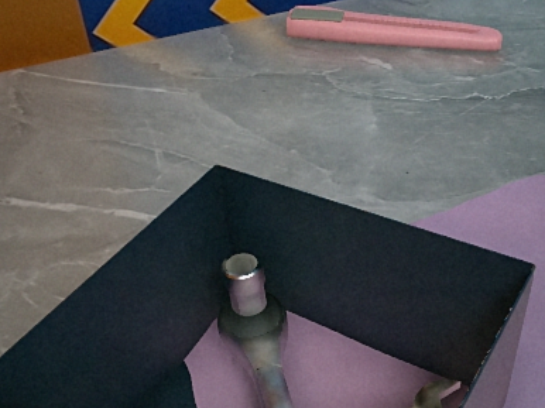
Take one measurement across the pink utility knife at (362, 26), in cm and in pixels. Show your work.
Physical size ~ 14.3 cm
Edges: (286, 19), (502, 40)
Size in the image = sqrt((502 - 286)**2 + (40 - 19)**2) = 217 px
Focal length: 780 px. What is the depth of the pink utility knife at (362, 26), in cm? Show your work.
Distance from the camera = focal length * physical size / size in the image = 780 * 14.3 / 217 = 51.4 cm
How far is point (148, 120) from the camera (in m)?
0.45
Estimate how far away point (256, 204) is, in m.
0.29
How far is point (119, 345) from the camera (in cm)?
27.3
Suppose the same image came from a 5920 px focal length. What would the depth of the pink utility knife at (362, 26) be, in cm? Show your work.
Distance from the camera = focal length * physical size / size in the image = 5920 * 14.3 / 217 = 390.1 cm
